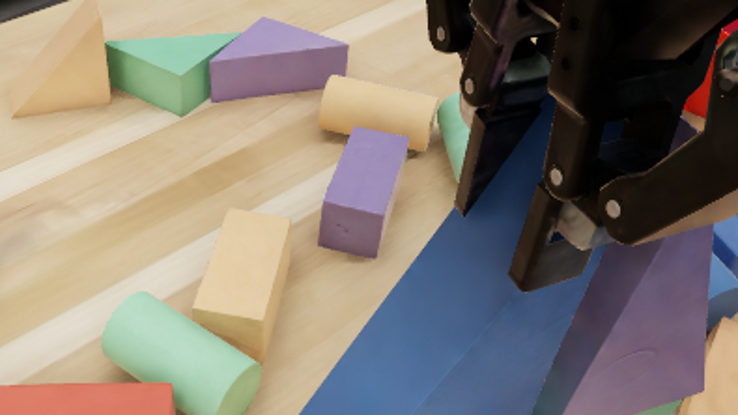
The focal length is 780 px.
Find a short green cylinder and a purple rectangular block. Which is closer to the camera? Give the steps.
Short green cylinder: at (212, 386), depth: about 36.2 cm
Purple rectangular block: at (367, 152), depth: about 48.5 cm
Compare the depths: 36.2 < 48.5
Closer: short green cylinder
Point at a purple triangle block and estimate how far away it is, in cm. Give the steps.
Position in the image: (255, 66)
Edge pixels: (209, 63), (349, 46)
Size in pixels = sqrt((349 - 209)^2 + (63 - 46)^2) = 141 px
Physical size: about 10.4 cm
Distance from the camera = focal length * physical size / size in pixels = 780 * 10.4 / 141 = 57.5 cm
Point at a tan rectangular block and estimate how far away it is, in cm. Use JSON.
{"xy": [230, 292], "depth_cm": 40.1}
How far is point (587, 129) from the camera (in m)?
0.169
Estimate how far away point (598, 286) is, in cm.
25.0
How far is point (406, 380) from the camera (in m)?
0.245
